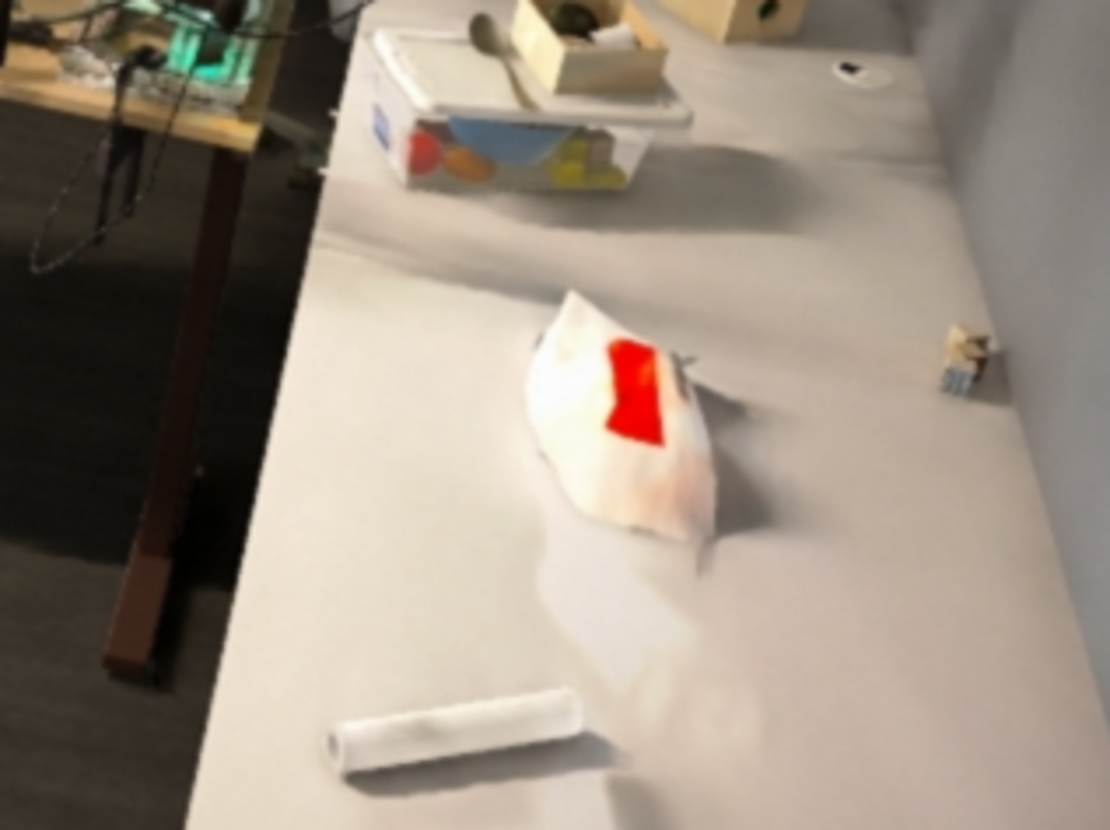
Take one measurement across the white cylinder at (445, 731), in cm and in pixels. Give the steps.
Real span ≈ 21.3 cm
Edge pixels: (325, 751), (580, 709)
Span in the image = √((580 − 325)² + (751 − 709)²) = 258 px
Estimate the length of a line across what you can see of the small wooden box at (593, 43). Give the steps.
Real span ≈ 17.7 cm
Edge pixels: (511, 43), (664, 43)
Span in the image = 664 − 511 = 153 px
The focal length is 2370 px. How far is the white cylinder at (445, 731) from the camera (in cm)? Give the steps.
Distance = focal length × real span / span in the image = 2370 × 21.3 / 258 = 195.7 cm
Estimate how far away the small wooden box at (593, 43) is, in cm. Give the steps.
Distance = focal length × real span / span in the image = 2370 × 17.7 / 153 = 274.2 cm
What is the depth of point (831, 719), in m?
1.999
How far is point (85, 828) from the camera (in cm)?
327.1
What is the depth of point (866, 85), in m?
3.160
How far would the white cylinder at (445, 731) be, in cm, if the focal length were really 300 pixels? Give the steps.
Distance = focal length × real span / span in the image = 300 × 21.3 / 258 = 24.8 cm
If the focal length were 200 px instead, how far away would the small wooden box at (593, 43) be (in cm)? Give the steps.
Distance = focal length × real span / span in the image = 200 × 17.7 / 153 = 23.1 cm
